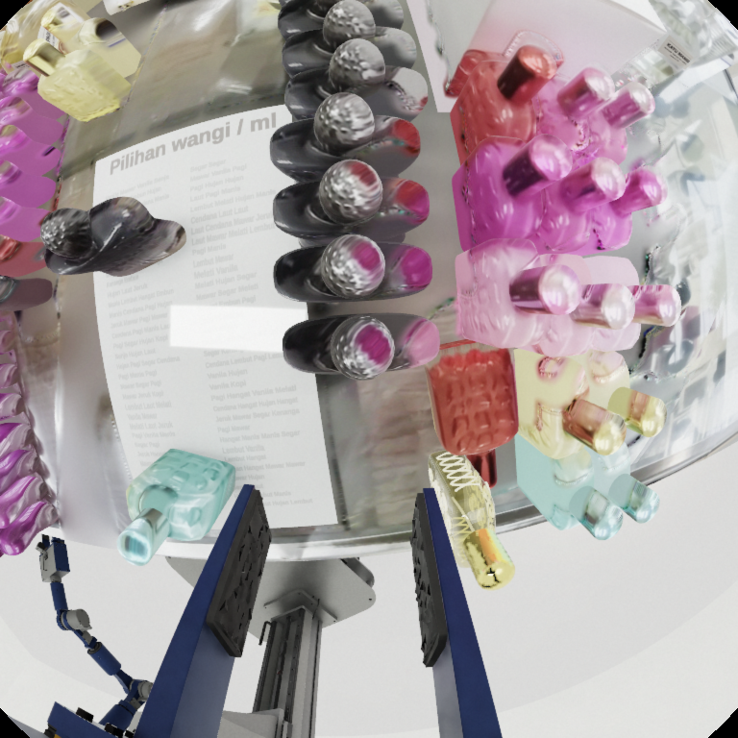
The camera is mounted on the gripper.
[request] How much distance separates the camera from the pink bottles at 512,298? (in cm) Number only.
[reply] 15.2
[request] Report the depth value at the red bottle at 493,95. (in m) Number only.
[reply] 0.139
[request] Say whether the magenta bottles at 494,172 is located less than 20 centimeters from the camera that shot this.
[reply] Yes
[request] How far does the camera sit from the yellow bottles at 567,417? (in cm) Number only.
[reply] 16.3
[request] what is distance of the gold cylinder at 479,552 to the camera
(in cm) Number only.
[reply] 15.9
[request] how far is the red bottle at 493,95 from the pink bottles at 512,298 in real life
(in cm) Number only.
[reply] 11.7
